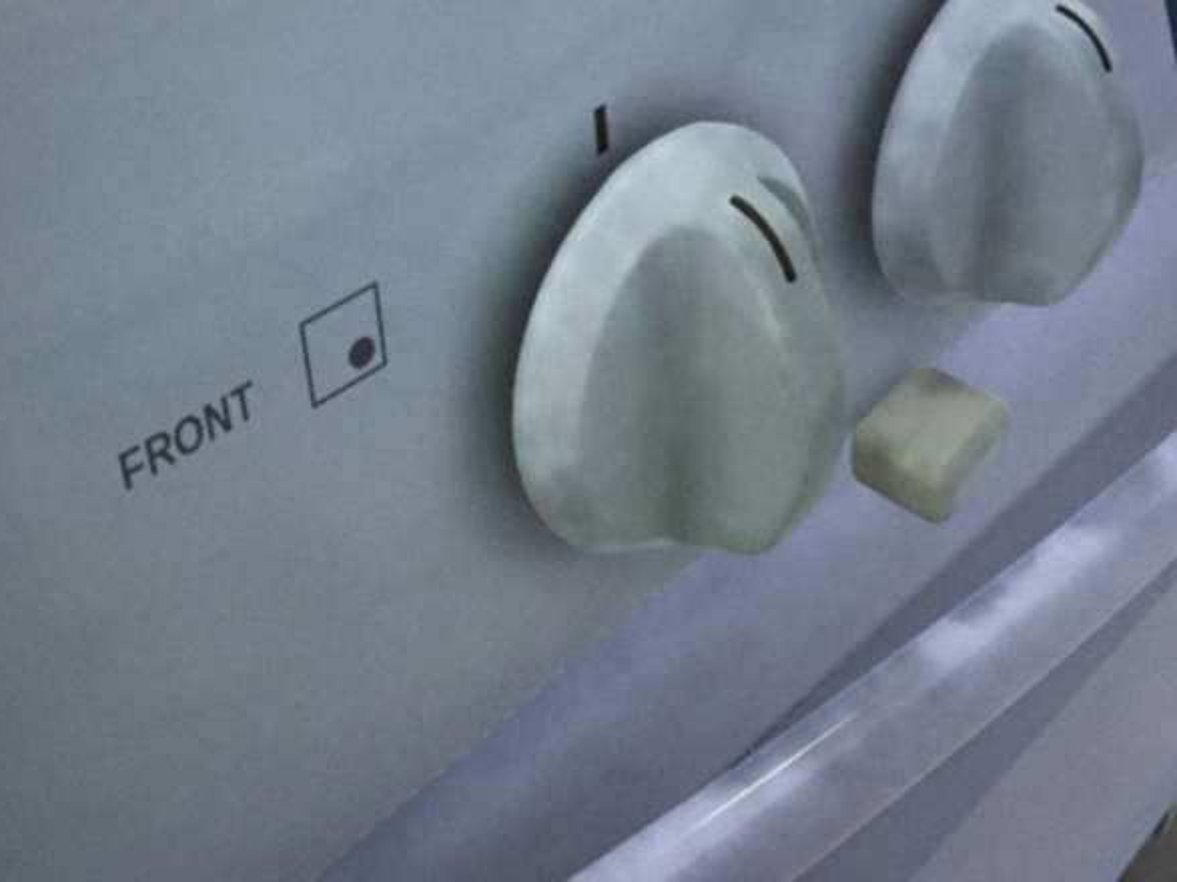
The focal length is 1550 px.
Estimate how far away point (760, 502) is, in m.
0.19
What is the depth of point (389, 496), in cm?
17.8
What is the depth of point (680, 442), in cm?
19.3
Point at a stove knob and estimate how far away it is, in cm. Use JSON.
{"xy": [971, 209], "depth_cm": 23.5}
